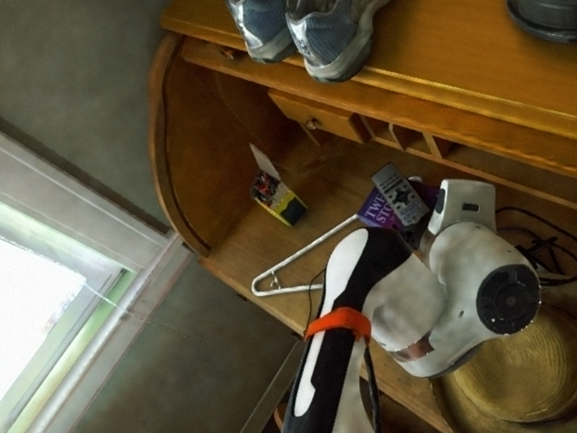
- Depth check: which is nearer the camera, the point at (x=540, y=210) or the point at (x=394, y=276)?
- The point at (x=394, y=276).
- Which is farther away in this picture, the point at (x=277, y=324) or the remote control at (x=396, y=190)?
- The point at (x=277, y=324).
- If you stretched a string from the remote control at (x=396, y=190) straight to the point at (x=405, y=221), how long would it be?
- About 62 mm.
